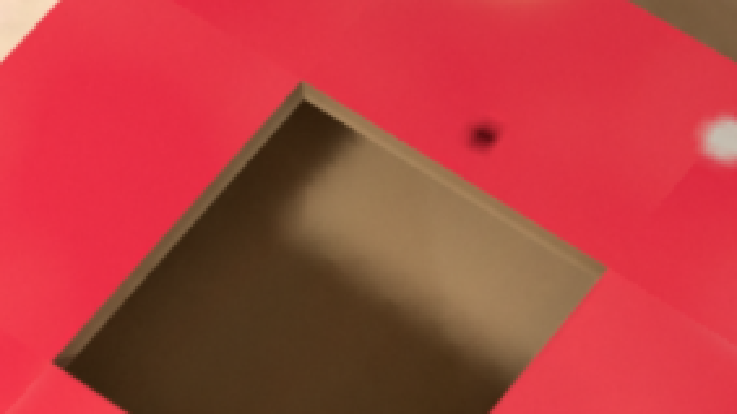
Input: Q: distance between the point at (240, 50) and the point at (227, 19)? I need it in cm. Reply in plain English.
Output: 0.4 cm or so.
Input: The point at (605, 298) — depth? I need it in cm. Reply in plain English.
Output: 29.9 cm from the camera.
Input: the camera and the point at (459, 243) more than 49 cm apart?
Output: nope
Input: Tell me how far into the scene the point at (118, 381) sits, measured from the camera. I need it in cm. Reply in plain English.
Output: Its depth is about 33.5 cm.
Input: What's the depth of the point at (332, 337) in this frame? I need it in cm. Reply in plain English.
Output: The point at (332, 337) sits about 33.7 cm away.
